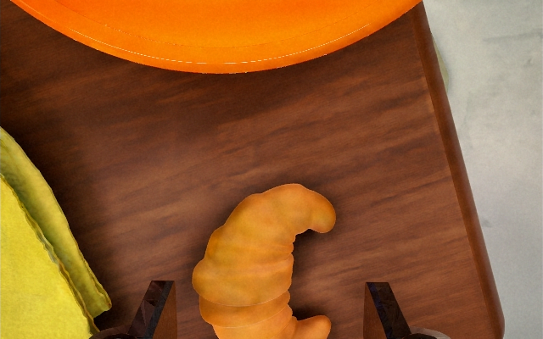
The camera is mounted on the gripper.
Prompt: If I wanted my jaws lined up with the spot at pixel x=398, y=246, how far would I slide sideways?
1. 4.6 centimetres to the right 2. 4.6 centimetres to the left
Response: 1

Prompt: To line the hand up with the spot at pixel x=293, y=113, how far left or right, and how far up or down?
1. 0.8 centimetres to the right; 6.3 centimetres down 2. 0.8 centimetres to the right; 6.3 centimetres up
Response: 2

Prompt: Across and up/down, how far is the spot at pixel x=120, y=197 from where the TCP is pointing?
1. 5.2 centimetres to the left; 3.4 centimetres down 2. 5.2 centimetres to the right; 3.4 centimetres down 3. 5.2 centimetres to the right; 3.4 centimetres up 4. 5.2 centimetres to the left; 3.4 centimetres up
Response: 4

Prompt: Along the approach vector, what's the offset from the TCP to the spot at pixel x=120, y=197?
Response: 0.9 centimetres

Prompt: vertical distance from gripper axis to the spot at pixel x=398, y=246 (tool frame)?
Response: 1.5 centimetres up

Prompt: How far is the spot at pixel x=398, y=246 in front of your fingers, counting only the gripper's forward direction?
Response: 1.1 centimetres

